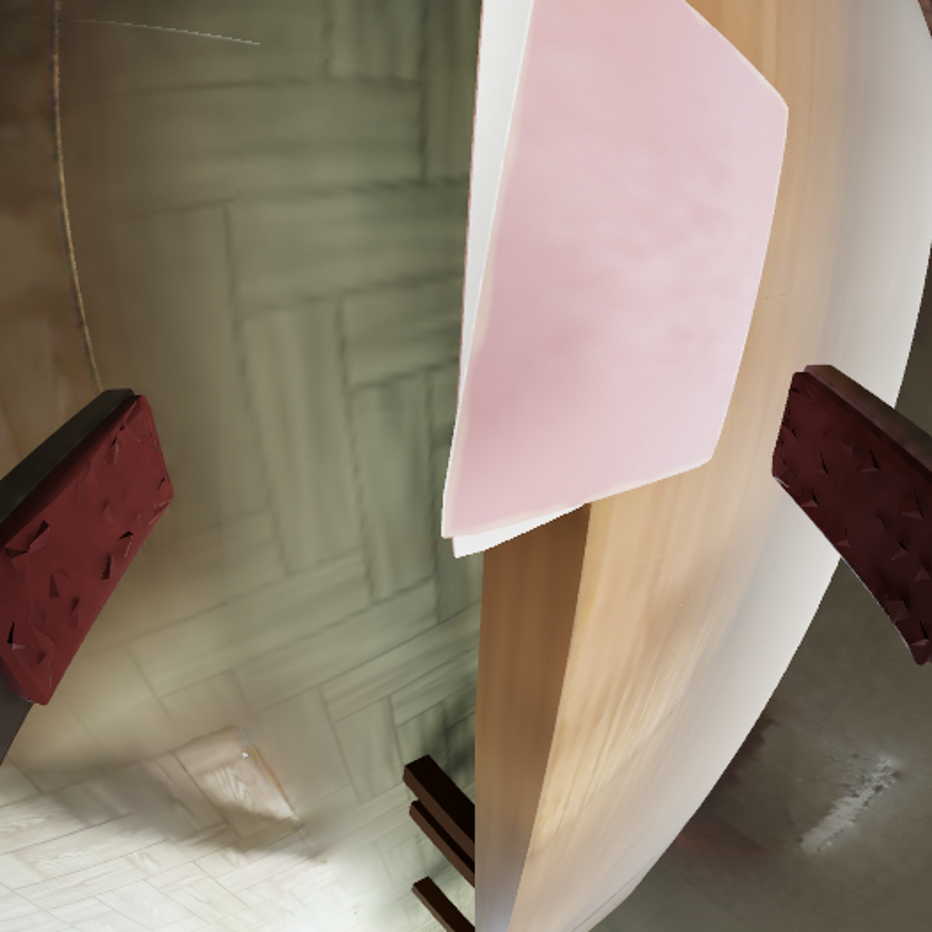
Depth to the pink square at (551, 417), please. Answer: About 9.2 centimetres
What's the sideways correction so the jaws line up with the pink square? Answer: 1.3 centimetres right
How far is the spot at (578, 128) displaced sideways from the gripper fingers? Answer: 1.6 centimetres right
How far from the tips of my gripper is the spot at (527, 459)? Answer: About 2.2 centimetres
